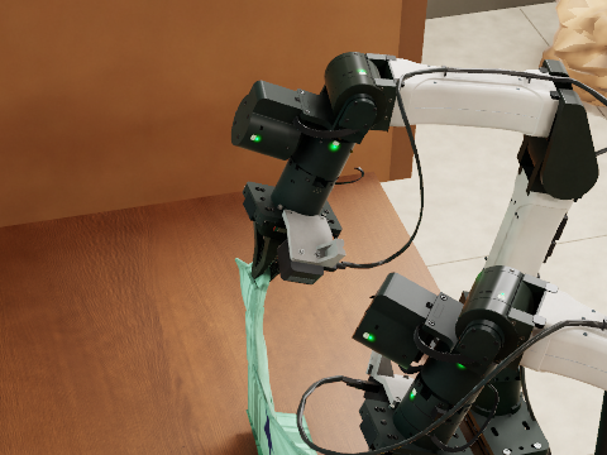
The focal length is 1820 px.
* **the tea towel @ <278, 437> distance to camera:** 6.3 ft
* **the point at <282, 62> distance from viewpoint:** 8.2 ft
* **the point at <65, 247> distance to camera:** 8.2 ft
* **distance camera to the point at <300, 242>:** 6.3 ft
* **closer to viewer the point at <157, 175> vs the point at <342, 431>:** the point at <342, 431>
